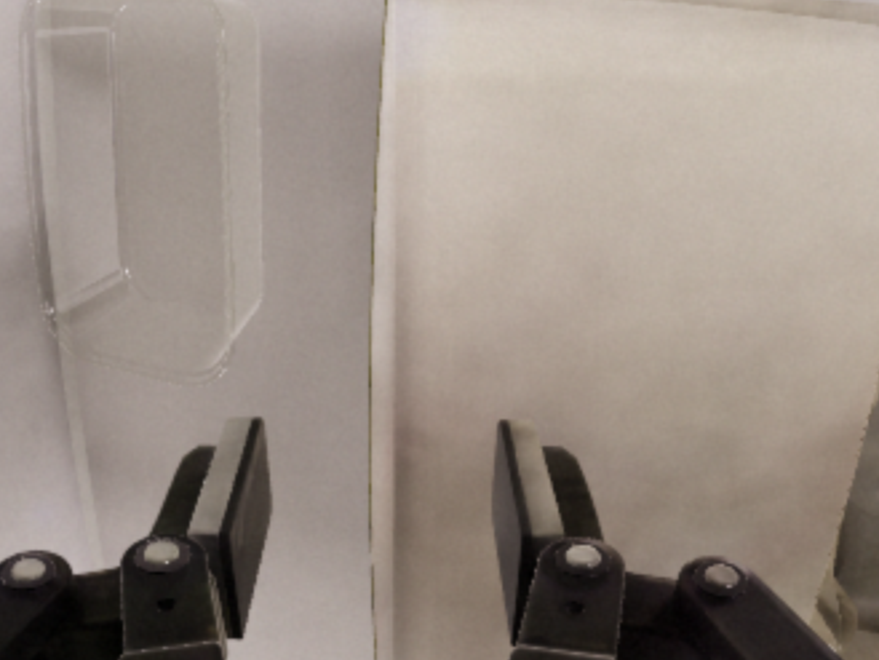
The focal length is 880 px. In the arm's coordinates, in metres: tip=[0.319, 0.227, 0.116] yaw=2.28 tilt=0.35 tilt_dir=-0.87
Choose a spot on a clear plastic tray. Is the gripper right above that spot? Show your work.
Clear plastic tray: pixel (148, 148)
Spot straight below the gripper: (471, 328)
Offset right in the image: about -0.203 m
Offset up in the image: about 0.000 m
Image right, in the arm's axes = (cos(yaw), sin(yaw)) = (cos(2.28), sin(2.28)) = (-0.651, 0.759)
Image up, in the arm's axes = (-sin(yaw), cos(yaw)) = (-0.759, -0.651)
Move = offset right * image right + offset up * image up = -0.203 * (-0.651, 0.759) + 0.000 * (-0.759, -0.651) = (0.132, -0.154) m
New position = tip + move = (0.319, 0.227) + (0.132, -0.154) = (0.451, 0.073) m
Distance to move = sqrt(0.132^2 + (-0.154)^2) = 0.203 m
Lined up (within 0.02 m)? 0.203 >= 0.02, so no
